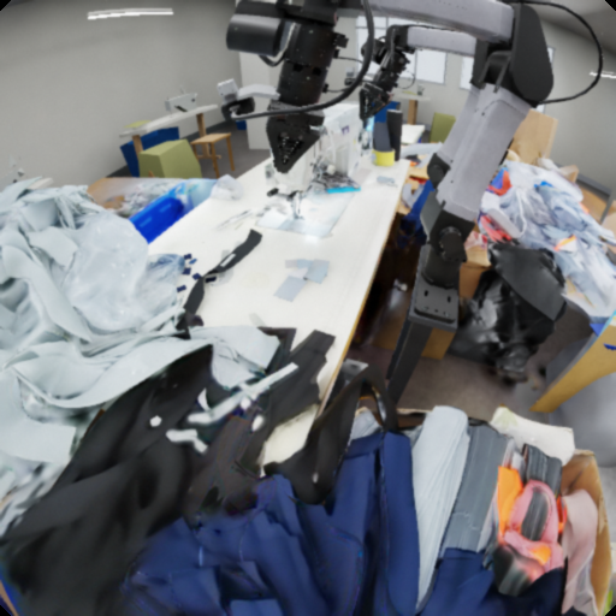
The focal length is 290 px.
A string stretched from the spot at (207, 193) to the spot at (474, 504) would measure 1479mm.
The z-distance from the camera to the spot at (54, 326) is 274mm.
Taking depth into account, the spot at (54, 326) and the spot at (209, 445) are 247mm apart.
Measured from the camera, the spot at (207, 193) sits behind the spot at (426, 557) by 1109mm.
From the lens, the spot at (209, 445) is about 301mm away.
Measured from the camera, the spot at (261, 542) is 213mm away.
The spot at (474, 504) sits 224mm from the camera.
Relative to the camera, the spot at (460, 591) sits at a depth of 147mm.
